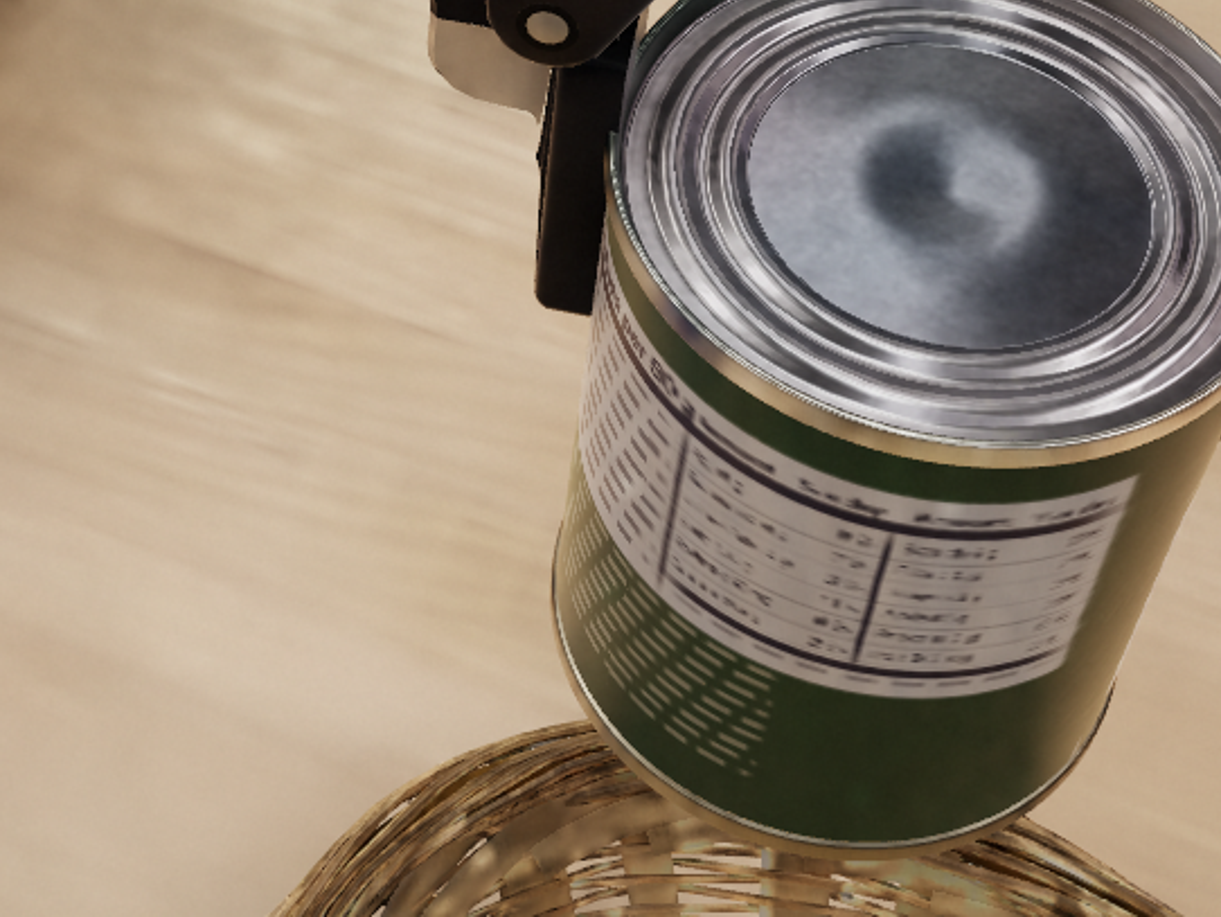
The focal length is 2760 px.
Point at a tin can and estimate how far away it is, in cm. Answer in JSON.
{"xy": [870, 566], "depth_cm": 25.9}
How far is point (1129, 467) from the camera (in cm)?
25.2
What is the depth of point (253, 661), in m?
0.422
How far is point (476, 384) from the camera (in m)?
0.459
